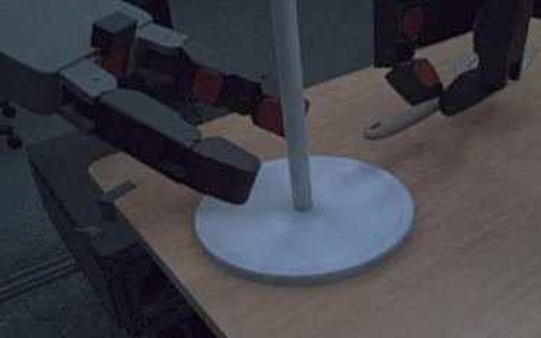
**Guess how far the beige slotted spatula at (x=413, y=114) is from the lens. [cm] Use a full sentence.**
The distance from the camera to the beige slotted spatula at (x=413, y=114) is 60.1 centimeters.

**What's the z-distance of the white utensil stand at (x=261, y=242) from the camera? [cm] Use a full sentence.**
From where the picture was taken, the white utensil stand at (x=261, y=242) is about 52.7 centimeters away.

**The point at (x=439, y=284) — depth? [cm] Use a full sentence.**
Looking through the camera, the point at (x=439, y=284) is about 47.3 centimeters away.

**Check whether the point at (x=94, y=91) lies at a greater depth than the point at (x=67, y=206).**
nope

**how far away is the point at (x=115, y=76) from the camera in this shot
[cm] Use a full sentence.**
From the viewpoint of this photo, the point at (x=115, y=76) is 59.2 centimeters away.

